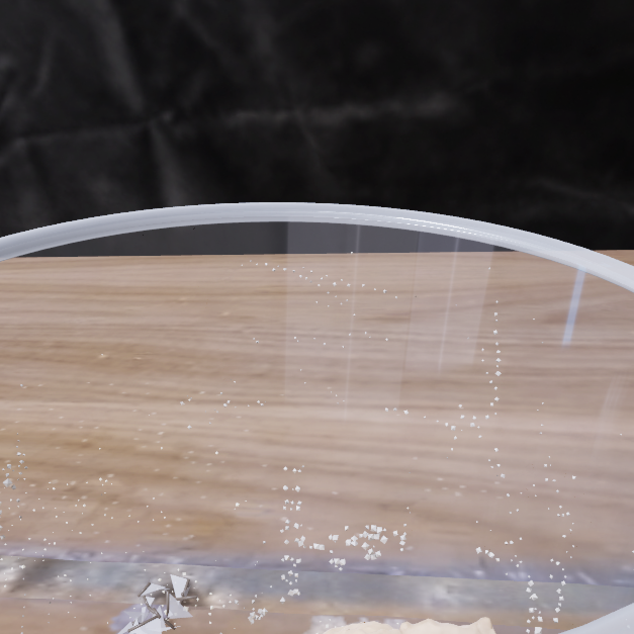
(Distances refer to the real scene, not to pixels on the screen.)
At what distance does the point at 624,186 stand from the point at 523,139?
0.065 meters

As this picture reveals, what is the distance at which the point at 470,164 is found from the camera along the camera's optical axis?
44.3cm

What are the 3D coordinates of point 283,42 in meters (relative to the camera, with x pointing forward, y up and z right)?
(0.424, 0.149, -0.018)

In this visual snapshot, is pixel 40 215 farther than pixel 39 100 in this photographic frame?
Yes

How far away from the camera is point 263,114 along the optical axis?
0.442 metres

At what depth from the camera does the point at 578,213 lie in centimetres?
44.8

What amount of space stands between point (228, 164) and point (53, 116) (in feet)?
0.349

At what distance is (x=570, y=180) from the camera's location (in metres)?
0.441

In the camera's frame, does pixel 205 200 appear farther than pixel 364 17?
Yes

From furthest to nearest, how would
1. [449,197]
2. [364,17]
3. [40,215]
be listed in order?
[40,215], [449,197], [364,17]

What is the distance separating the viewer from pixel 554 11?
1.335ft

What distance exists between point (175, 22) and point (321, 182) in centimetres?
11.8

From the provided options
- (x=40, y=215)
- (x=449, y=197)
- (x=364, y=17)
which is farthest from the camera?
(x=40, y=215)

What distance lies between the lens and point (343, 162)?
450mm

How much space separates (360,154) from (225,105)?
0.081 meters

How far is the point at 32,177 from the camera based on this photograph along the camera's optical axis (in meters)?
0.476

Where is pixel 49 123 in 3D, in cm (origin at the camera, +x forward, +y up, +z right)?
(46.0, 11.4, -15.8)

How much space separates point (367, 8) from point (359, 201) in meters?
0.106

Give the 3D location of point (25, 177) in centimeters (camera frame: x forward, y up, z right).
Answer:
(47.6, 8.5, -17.8)

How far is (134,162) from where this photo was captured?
46.7cm

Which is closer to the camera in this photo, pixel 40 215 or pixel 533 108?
pixel 533 108

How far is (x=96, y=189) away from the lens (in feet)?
1.569

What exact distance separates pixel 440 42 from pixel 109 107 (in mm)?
192
